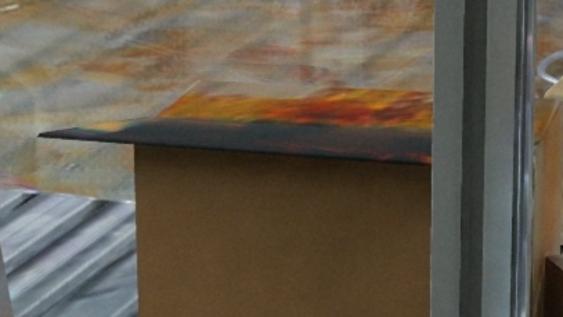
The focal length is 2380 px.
Prompt: From where the camera stands, is the point at (137, 212) or the point at (17, 68) closer? Answer in a sentence.
Response: The nearer one is the point at (137, 212).

Prompt: Of the point at (376, 205) and the point at (133, 274), which is a longer way from the camera? Answer in a sentence.
Response: The point at (133, 274) is further away.

Prompt: how far is it the point at (284, 216) to the point at (133, 274)
Tell me briefly.
Response: Approximately 201 millimeters.

Prompt: How far off is the point at (21, 57) from whoever took this picture? Answer in a sentence.
Response: The camera is 1512 millimeters from the point at (21, 57).

